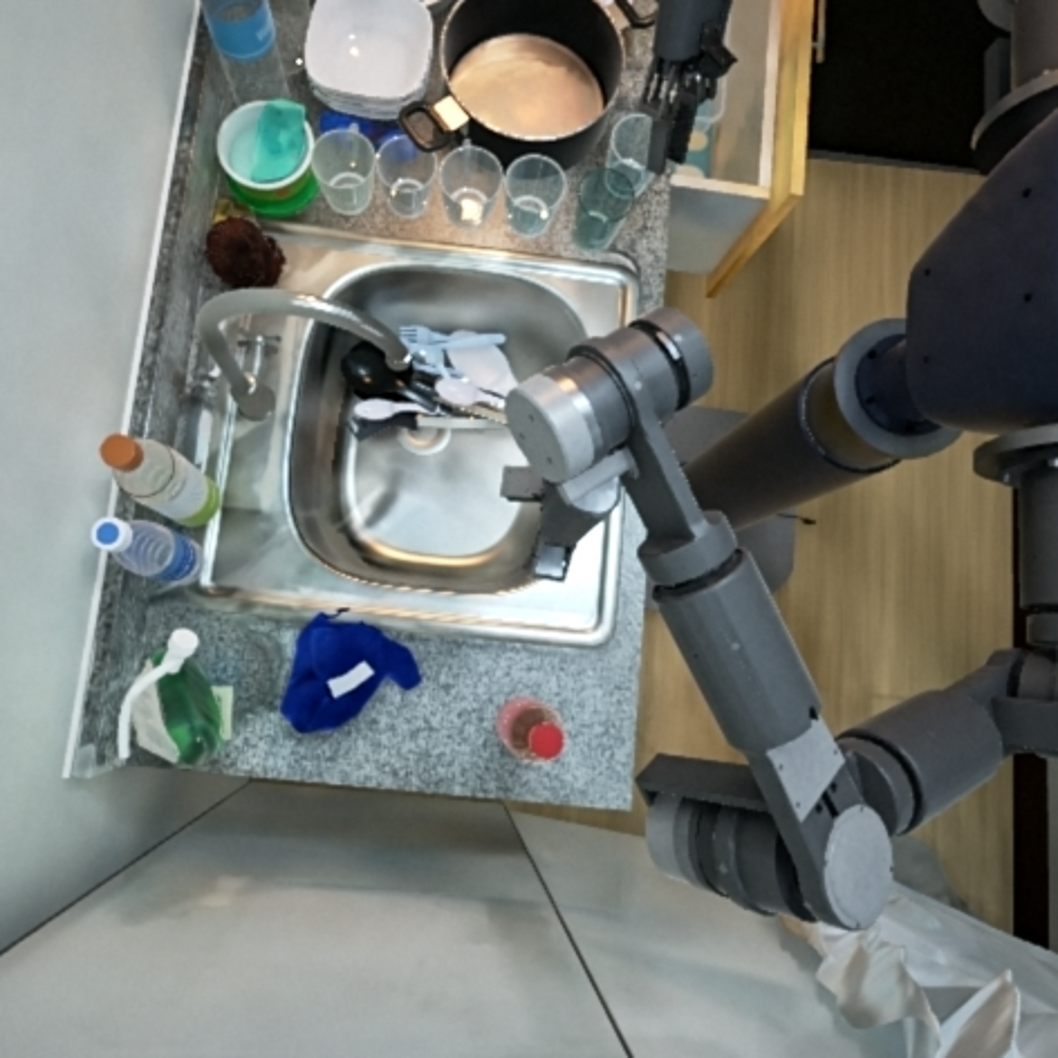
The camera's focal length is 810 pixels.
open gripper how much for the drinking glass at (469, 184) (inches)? Best guess: 3.5 in.
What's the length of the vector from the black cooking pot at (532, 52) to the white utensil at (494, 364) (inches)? Looks like 16.8 in.
